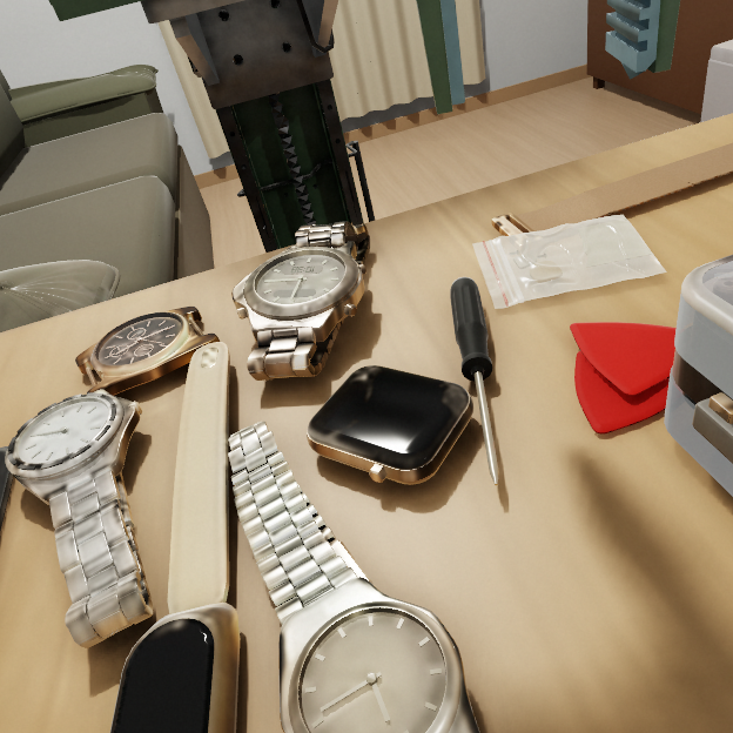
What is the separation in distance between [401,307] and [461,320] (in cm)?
3.7

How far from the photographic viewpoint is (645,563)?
0.126 m

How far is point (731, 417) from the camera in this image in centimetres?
11.3

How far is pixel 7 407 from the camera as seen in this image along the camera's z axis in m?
0.228

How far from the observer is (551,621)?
0.396ft

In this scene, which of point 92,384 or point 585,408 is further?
point 92,384

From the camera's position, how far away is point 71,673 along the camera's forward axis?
136 millimetres

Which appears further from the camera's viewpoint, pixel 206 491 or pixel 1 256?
pixel 1 256

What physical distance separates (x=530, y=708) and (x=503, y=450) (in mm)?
65

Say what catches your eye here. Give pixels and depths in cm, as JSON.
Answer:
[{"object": "black handled small screwdriver", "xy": [462, 314], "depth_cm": 19.4}, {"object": "red pick", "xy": [619, 357], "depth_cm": 17.2}, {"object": "small clear zip bag", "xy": [530, 263], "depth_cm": 21.7}, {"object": "silver watch", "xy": [367, 656], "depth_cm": 11.0}, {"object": "beige fitness band", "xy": [177, 719], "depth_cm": 10.9}]

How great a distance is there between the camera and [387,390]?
17.1 centimetres

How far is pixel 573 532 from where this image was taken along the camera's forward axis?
0.445ft

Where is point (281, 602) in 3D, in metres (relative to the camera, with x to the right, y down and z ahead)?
(-0.018, 0.051, 0.132)

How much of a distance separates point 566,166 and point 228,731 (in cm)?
27.4

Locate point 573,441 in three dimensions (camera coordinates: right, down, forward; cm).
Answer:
(5.5, 2.0, 15.7)

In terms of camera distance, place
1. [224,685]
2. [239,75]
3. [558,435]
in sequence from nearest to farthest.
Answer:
[224,685] → [558,435] → [239,75]

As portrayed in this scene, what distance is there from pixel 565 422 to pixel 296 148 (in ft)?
2.313

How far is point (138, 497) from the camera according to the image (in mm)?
176
